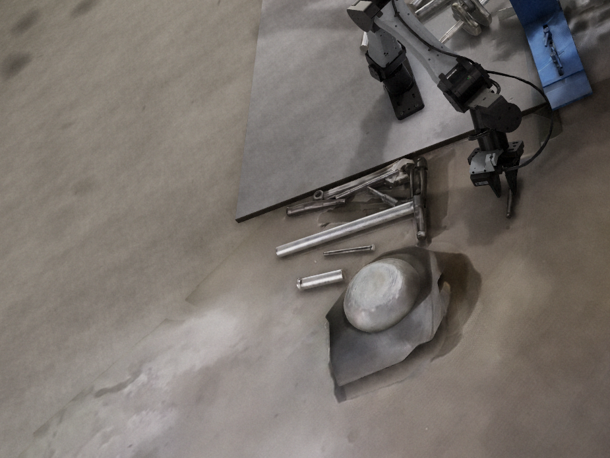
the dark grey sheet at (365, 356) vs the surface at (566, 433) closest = surface at (566, 433)
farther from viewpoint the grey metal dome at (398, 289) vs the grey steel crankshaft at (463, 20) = grey steel crankshaft
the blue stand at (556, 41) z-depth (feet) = 7.2
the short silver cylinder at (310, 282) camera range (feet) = 7.1
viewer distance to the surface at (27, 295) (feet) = 8.9
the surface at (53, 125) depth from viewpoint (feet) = 10.4
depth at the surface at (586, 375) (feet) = 5.7
